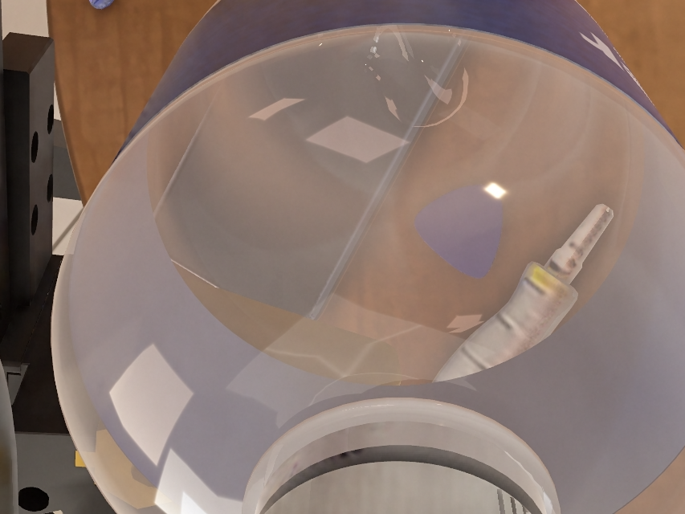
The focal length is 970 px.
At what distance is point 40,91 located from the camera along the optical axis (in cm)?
18.7

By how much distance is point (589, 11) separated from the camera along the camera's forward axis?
329 mm

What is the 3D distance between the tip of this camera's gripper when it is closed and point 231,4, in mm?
86

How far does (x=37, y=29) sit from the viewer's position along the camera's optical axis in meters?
1.219

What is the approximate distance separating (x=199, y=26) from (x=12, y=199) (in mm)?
64

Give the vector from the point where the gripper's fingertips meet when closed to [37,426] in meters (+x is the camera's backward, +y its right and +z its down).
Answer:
(-0.074, -0.054, -0.004)

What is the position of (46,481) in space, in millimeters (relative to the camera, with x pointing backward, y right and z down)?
(-171, -53, 40)

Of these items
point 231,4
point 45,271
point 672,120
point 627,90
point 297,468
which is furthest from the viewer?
point 672,120

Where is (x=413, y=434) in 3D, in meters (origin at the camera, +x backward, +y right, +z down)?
(-0.090, 0.007, 0.016)

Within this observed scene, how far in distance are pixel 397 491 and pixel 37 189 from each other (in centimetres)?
13.4

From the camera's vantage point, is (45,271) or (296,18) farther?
(45,271)

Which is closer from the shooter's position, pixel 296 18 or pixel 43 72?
pixel 296 18

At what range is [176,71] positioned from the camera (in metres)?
0.127

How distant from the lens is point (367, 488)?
0.274ft

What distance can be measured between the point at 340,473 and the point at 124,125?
0.297 meters

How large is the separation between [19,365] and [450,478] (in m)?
0.121

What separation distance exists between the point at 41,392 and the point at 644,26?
238mm

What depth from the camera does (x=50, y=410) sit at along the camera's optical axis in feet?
0.563

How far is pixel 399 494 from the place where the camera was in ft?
0.271

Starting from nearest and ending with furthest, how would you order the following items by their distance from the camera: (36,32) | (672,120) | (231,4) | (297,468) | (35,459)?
(297,468), (231,4), (35,459), (672,120), (36,32)

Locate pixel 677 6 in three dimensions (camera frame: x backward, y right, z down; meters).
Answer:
(-0.323, 0.111, -0.083)

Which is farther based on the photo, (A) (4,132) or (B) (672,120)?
(B) (672,120)

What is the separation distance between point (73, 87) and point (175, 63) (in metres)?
0.248

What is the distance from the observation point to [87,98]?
1.202 feet

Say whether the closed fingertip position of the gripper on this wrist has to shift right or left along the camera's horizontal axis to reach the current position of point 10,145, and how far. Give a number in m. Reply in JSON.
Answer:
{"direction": "left", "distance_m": 0.063}

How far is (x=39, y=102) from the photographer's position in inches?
7.38
